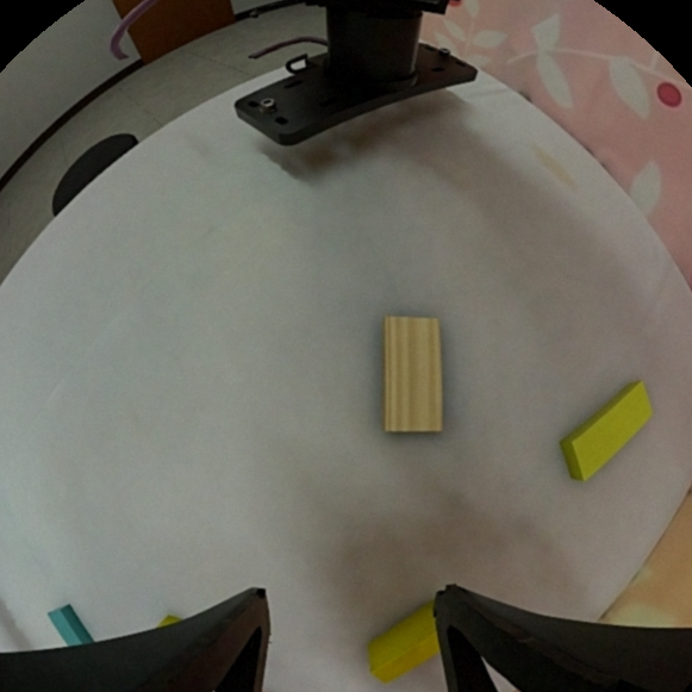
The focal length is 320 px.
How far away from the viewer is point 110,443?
161mm

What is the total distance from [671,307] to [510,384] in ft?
0.74

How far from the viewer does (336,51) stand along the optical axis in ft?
0.49

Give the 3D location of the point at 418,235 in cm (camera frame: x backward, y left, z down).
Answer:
(-19.6, -4.7, -7.3)

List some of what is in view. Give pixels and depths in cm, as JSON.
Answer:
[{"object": "teal block", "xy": [75, 629], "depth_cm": 10.9}, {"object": "striped wooden block", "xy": [403, 335], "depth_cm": 16.3}, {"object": "long yellow block", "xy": [629, 407], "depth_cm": 15.4}]

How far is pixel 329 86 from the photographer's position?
0.17 m

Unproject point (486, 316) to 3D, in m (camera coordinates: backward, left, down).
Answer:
(-0.182, -0.086, -0.020)

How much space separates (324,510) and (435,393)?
8.6cm

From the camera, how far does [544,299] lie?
18.6 centimetres

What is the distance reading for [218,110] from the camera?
0.24 meters

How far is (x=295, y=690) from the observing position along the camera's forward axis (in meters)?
0.12

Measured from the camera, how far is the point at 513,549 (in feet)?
0.48

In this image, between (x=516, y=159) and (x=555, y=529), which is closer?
(x=555, y=529)

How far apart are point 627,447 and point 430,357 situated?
17.6cm

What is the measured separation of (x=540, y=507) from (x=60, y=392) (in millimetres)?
344

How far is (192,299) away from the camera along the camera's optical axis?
0.18m

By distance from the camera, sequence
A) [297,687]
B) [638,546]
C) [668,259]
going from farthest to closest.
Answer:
1. [668,259]
2. [638,546]
3. [297,687]

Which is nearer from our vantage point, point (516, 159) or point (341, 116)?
point (341, 116)
